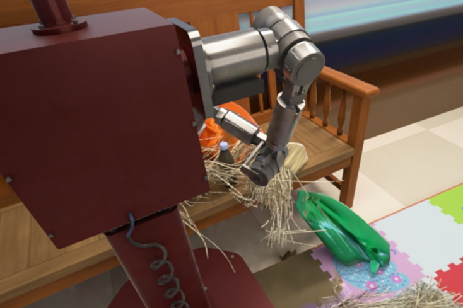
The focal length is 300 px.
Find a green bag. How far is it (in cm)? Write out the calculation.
Location: (348, 240)
Edge pixels: (299, 190), (380, 267)
Size in pixels = sqrt((380 - 299)**2 + (267 - 190)**2) = 112 px
Actual size ~ 52.6 cm
Depth = focal length * actual size / size in pixels = 300 * 52.6 / 112 = 140.9 cm
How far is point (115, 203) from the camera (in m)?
0.489
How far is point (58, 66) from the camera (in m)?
0.358
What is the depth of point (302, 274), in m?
1.440
